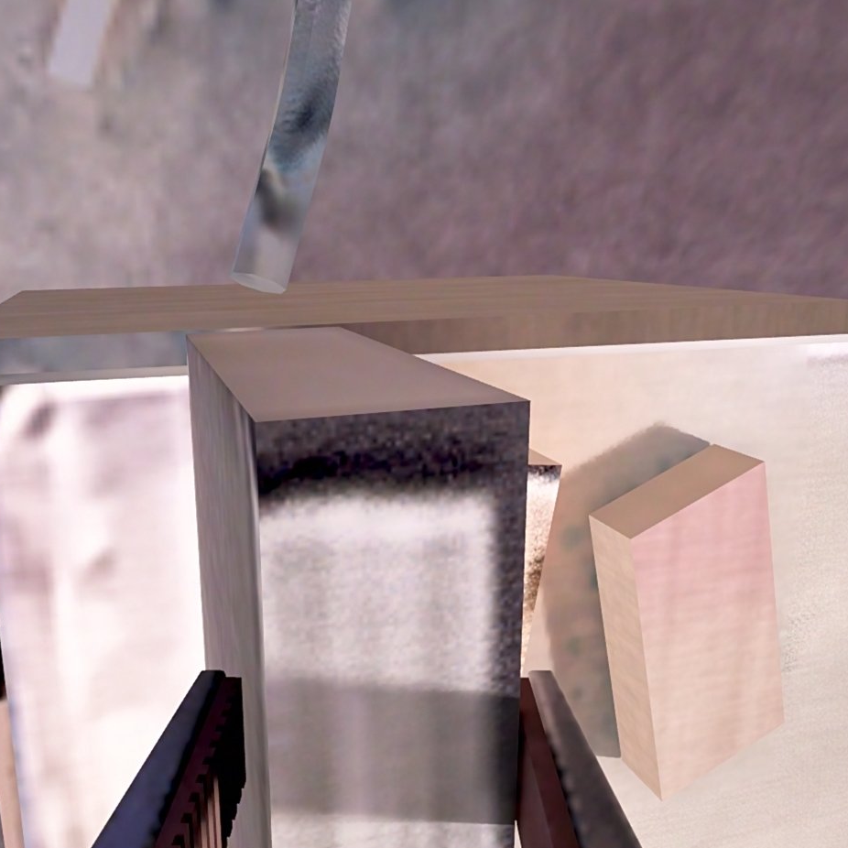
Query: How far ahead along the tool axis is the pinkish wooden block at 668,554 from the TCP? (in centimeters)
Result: approx. 9.5 centimeters
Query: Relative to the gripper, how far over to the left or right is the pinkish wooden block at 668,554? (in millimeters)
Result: 79 millimeters to the right
